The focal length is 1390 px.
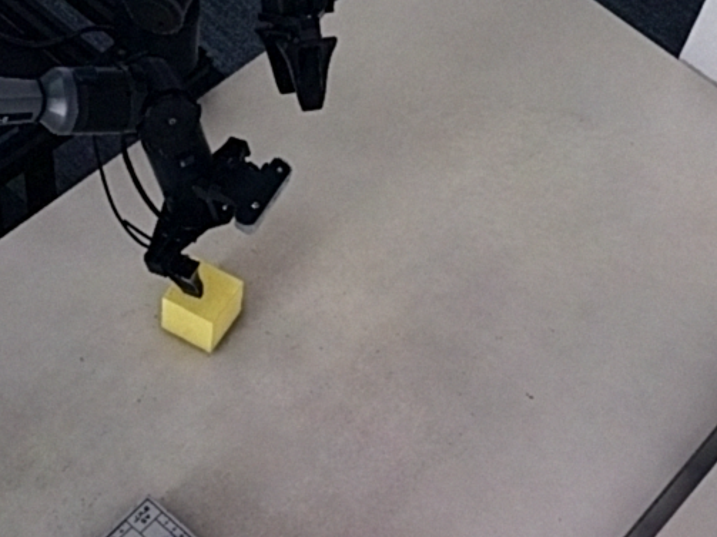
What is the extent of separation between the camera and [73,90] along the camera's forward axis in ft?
3.80

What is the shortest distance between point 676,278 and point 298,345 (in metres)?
0.45

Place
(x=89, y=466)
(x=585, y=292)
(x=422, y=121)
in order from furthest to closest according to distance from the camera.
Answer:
(x=422, y=121) > (x=585, y=292) > (x=89, y=466)

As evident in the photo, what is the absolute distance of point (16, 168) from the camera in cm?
160.5

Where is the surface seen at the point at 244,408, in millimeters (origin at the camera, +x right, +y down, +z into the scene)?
(-117, 144, 1438)

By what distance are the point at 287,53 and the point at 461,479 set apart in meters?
0.47

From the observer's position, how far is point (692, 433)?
1.49 metres

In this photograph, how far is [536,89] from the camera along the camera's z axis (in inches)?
68.13

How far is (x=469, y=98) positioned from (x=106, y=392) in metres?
0.59

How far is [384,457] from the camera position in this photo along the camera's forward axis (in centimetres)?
142.7

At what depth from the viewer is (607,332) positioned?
1.54 metres

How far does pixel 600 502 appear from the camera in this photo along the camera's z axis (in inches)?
56.30

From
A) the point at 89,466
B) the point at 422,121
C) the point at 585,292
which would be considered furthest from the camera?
the point at 422,121

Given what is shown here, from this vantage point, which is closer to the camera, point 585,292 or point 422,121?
point 585,292

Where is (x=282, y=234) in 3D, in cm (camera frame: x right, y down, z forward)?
(-8.4, -3.8, 156.2)

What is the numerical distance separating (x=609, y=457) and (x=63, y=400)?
56.7 centimetres

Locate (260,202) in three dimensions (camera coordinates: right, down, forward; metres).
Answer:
(-0.090, -0.060, 1.278)

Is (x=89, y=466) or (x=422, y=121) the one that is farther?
(x=422, y=121)

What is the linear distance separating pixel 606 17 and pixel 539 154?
0.26m

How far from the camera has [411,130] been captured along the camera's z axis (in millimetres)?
1668

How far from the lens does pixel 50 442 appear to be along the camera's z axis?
139.1cm

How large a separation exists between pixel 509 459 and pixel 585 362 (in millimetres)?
152
